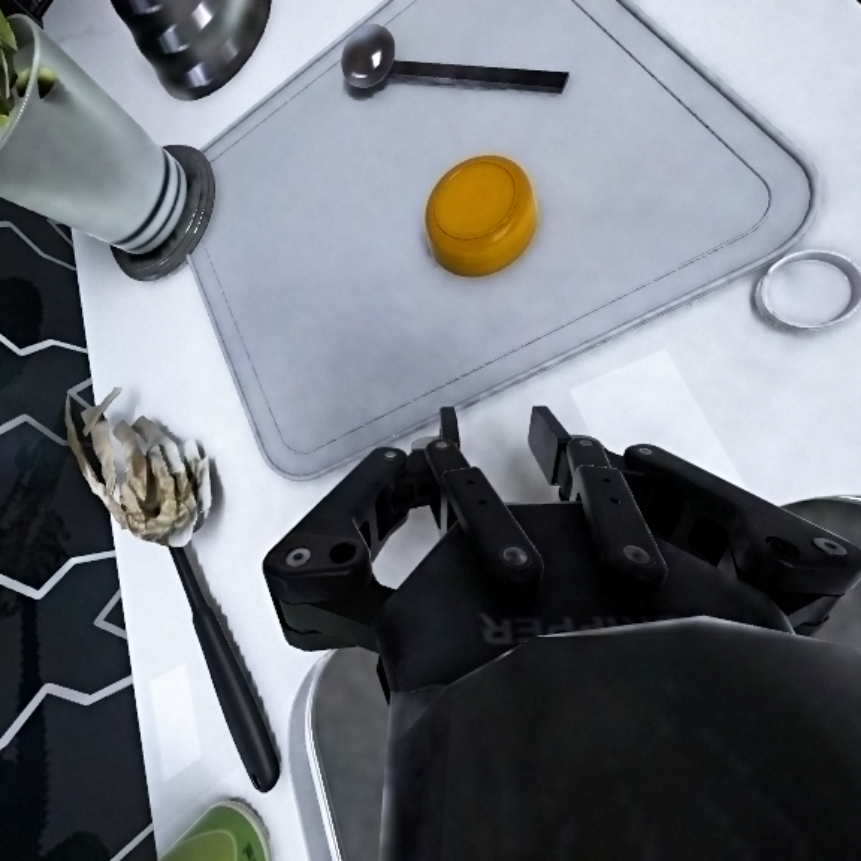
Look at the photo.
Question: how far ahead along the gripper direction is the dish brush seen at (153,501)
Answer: 6.1 centimetres

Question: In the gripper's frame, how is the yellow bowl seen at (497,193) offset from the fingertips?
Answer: right 1.3 centimetres / up 11.1 centimetres / forward 10.7 centimetres

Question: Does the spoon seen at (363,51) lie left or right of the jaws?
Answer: left

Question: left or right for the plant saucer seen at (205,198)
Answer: left

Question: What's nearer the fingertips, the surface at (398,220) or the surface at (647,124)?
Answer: the surface at (398,220)

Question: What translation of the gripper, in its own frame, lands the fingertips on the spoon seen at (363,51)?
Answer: left 8.1 centimetres / up 21.9 centimetres / forward 21.7 centimetres

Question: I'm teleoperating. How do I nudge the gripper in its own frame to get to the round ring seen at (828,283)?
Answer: right 18.2 centimetres / up 6.2 centimetres / forward 4.1 centimetres

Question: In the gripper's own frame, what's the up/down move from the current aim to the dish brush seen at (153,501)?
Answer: down 9.5 centimetres

